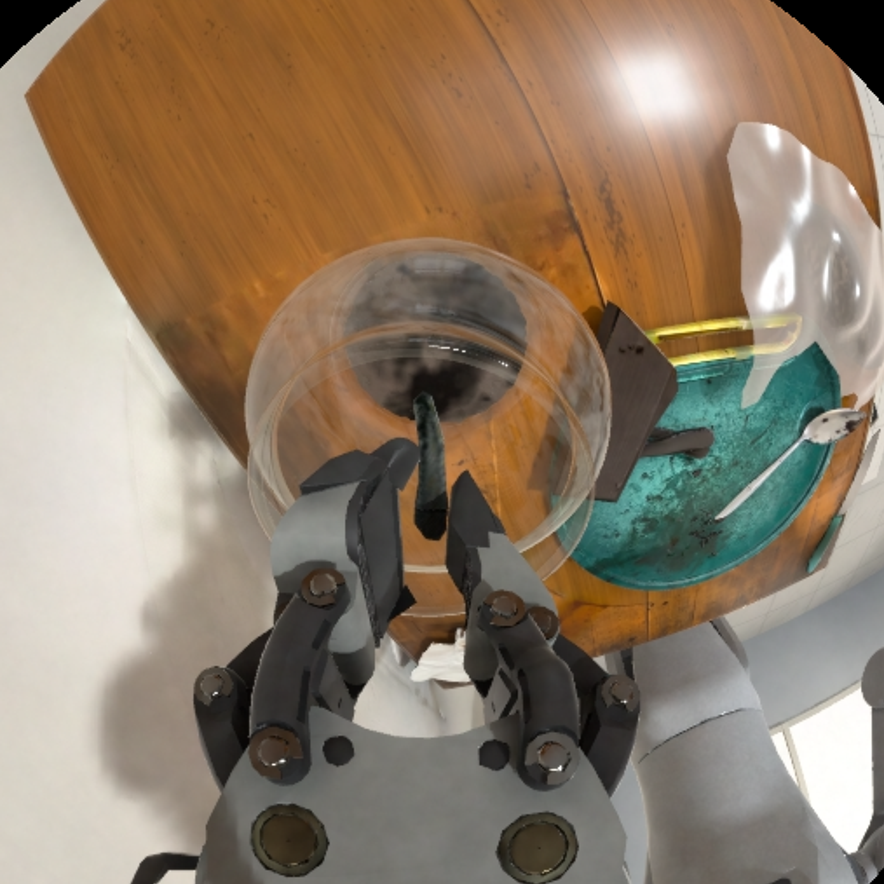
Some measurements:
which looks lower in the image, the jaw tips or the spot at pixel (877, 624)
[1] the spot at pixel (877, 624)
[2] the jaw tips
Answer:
1
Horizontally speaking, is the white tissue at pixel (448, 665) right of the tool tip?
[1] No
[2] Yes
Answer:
2
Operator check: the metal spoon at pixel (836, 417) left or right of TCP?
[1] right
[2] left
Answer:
1
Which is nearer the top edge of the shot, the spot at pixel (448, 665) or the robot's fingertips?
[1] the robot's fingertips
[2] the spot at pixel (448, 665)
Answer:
1
